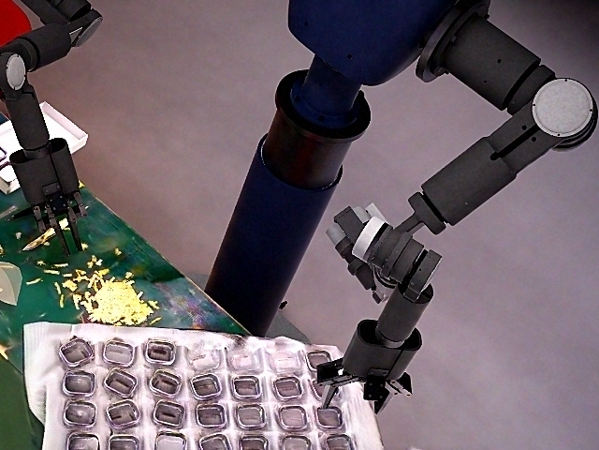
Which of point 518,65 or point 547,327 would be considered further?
point 547,327

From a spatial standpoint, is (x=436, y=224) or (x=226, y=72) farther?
(x=226, y=72)

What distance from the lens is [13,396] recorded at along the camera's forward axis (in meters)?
1.499

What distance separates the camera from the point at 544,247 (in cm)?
319.8

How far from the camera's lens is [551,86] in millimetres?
1479

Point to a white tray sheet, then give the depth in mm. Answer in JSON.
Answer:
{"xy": [271, 356], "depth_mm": 1686}

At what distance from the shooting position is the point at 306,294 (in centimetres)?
277.1

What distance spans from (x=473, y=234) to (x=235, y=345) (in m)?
1.626

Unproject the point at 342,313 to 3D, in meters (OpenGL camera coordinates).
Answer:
(0.121, -0.251, -2.765)

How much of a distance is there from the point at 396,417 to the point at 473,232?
0.800 m

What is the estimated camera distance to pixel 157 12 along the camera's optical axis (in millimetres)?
3394

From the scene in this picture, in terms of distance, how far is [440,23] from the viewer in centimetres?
151.9

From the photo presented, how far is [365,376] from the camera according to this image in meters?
1.367

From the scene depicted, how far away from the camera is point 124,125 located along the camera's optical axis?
117.81 inches

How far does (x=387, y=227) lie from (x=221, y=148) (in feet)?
6.176

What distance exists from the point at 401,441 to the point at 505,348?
0.506 m

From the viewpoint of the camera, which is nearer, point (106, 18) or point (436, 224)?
point (436, 224)

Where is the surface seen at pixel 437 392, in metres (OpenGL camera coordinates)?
(0.380, -0.460, -2.685)
